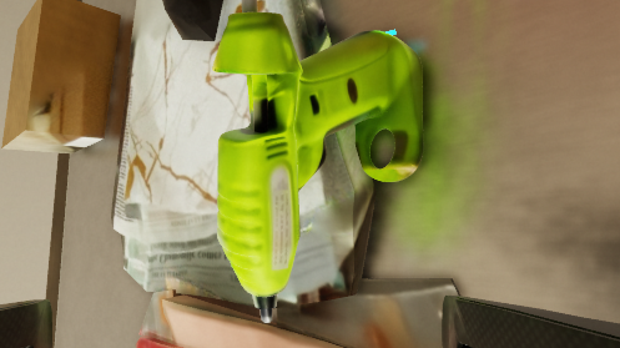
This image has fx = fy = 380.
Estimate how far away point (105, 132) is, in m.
0.63
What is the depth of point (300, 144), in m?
0.20
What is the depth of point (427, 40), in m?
0.25
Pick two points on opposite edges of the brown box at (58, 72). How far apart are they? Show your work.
Actual size ~ 17.8 cm
Endpoints: (12, 67), (112, 80)
Size in the image = sqrt((112 - 12)**2 + (80 - 67)**2) = 101 px
